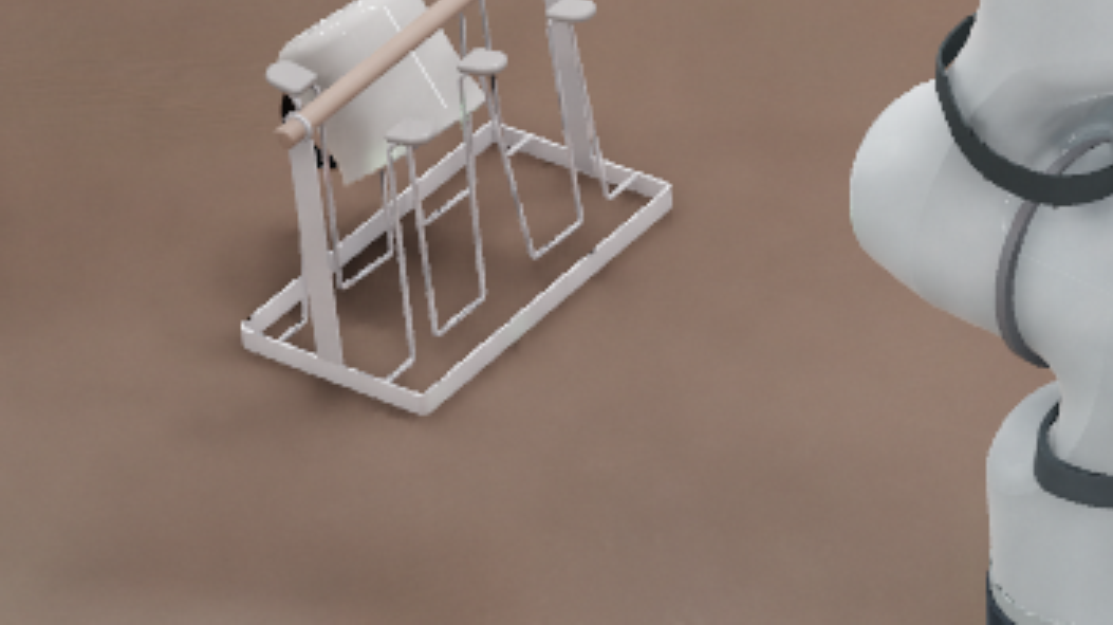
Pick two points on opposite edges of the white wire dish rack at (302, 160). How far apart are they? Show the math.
True span ≈ 24.3 cm
Opposite edges: (241, 325), (579, 60)
Span in the image = √((579 − 241)² + (325 − 60)²) = 429 px
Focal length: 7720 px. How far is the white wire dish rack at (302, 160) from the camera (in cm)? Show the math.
Distance from the camera = focal length × true span / span in the image = 7720 × 24.3 / 429 = 437.3 cm
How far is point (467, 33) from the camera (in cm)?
447.8
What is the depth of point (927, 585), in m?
4.017
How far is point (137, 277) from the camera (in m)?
4.301
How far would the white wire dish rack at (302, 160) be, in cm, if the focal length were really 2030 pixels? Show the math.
Distance from the camera = focal length × true span / span in the image = 2030 × 24.3 / 429 = 115.0 cm
